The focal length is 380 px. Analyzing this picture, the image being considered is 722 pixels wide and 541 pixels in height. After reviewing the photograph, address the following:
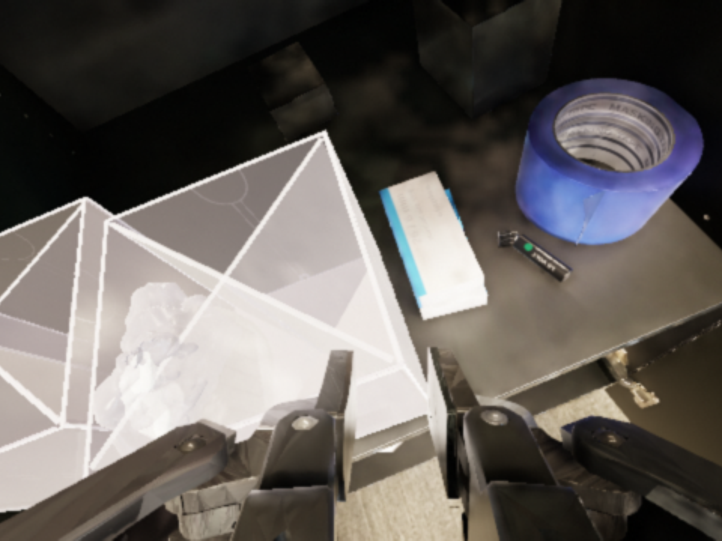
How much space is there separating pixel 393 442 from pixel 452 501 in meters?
0.489

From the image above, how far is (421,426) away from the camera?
0.285m

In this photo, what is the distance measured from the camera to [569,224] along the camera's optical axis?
0.975 ft

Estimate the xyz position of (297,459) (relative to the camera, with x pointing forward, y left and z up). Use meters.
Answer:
(0.063, 0.010, -0.031)

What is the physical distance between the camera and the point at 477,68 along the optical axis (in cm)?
35.3

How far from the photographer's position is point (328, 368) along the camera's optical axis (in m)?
0.103

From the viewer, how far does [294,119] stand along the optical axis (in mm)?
444

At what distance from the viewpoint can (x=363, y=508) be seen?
27.45 inches

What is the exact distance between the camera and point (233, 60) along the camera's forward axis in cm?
57.3

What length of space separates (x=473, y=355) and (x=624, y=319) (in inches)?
4.58

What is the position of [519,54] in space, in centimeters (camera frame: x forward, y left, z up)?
(36.0, -15.4, 20.8)

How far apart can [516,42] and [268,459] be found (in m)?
0.407

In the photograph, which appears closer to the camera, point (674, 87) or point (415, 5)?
point (674, 87)

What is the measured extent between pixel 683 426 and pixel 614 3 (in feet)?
1.510

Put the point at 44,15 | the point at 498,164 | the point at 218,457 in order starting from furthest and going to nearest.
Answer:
1. the point at 44,15
2. the point at 498,164
3. the point at 218,457

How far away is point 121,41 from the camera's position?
0.512m

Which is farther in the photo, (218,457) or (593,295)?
(593,295)
